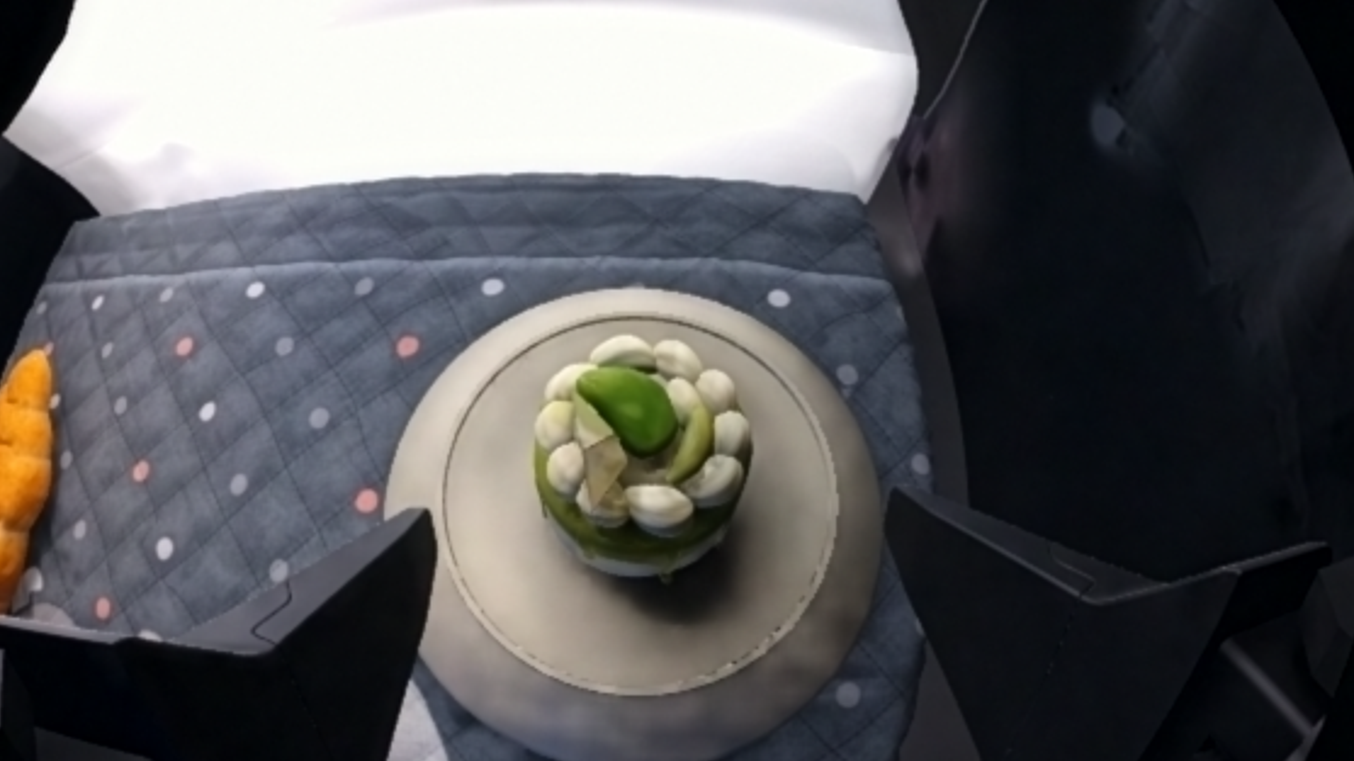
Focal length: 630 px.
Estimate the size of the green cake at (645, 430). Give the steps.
Real size ≈ 7.0 cm
Opposite edges: (622, 575), (659, 343)
Apparent size = √((659 - 622)² + (575 - 343)²) = 235 px
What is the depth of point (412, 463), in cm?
22.9
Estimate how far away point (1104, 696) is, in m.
0.057
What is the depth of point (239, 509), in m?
0.237
